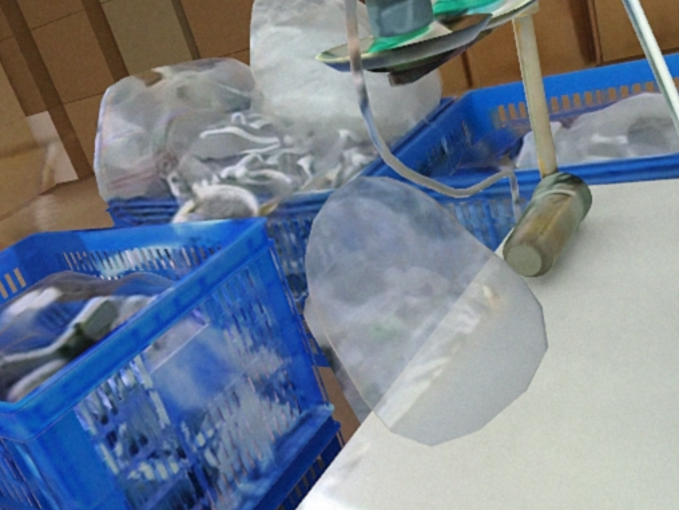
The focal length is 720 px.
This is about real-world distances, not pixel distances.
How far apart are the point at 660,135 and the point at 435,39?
1234 mm

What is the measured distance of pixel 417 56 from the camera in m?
0.429

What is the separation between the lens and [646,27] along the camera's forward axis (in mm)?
207

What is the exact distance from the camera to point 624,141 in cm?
148.7

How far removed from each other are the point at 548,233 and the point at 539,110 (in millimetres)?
154

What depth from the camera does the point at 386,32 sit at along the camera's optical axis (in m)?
0.451

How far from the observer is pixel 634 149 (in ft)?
4.817

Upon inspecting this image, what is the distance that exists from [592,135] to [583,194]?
0.925 m

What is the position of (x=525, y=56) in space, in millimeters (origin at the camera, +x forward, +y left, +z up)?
(661, -167, 178)

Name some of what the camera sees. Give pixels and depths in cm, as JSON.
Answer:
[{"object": "translucent bag", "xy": [437, 307], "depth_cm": 46.3}]

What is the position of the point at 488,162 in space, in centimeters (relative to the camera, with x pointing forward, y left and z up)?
(182.4, -37.0, 23.0)

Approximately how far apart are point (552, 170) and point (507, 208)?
0.928m

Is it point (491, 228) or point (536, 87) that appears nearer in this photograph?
point (536, 87)

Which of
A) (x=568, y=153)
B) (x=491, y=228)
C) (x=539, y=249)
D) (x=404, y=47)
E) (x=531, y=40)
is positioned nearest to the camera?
(x=404, y=47)

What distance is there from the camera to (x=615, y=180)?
140.3cm

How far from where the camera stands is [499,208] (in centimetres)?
155.8

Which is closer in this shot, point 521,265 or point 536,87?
point 521,265

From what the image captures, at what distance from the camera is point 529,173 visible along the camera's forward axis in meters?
1.482
